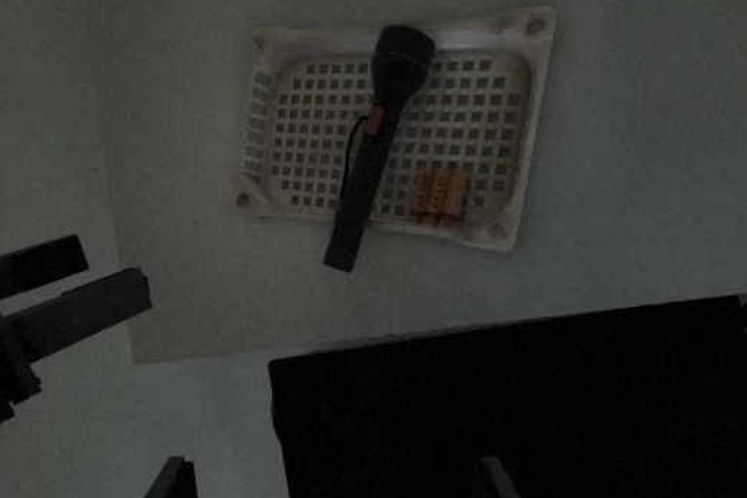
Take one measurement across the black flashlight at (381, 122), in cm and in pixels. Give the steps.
Actual size ≈ 18.2 cm
Edge pixels: (340, 247), (412, 29)
Apparent size = √((412 - 340)² + (247 - 29)²) = 230 px
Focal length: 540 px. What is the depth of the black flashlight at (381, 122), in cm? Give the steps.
Distance from the camera = focal length · actual size / apparent size = 540 · 18.2 / 230 = 42.7 cm
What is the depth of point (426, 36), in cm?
43.6
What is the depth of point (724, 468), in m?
0.519
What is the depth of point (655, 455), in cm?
54.6
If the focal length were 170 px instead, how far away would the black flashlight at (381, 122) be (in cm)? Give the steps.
Distance from the camera = focal length · actual size / apparent size = 170 · 18.2 / 230 = 13.5 cm
